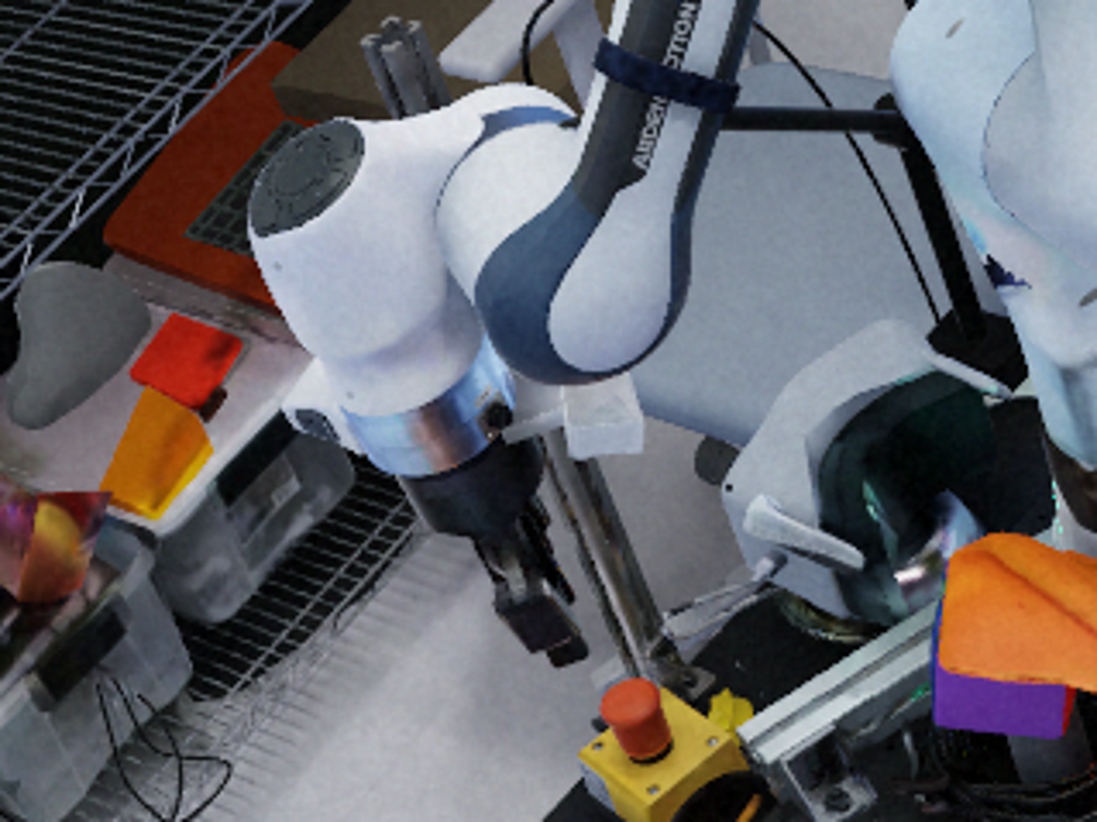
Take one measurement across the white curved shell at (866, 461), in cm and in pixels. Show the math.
Actual size ≈ 17.9 cm
Edge pixels: (790, 590), (932, 351)
Apparent size = √((932 - 790)² + (590 - 351)²) = 278 px
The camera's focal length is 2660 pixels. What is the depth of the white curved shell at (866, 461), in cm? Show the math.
Distance from the camera = focal length · actual size / apparent size = 2660 · 17.9 / 278 = 171.3 cm
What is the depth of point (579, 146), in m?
1.225
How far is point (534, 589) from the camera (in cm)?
140.9
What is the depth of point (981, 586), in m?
1.487
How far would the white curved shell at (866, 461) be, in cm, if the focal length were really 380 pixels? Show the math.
Distance from the camera = focal length · actual size / apparent size = 380 · 17.9 / 278 = 24.5 cm
